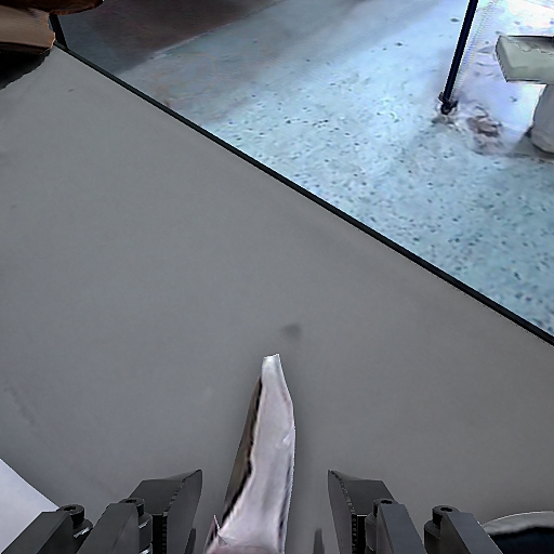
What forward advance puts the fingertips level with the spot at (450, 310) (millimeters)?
68 millimeters
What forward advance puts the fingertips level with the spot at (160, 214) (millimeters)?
109 millimeters
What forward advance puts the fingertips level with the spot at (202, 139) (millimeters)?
152 millimeters
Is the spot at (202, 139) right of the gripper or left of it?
Left
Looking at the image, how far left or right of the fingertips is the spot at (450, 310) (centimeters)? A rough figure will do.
Right: 9 centimeters
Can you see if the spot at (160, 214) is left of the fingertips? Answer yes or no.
Yes
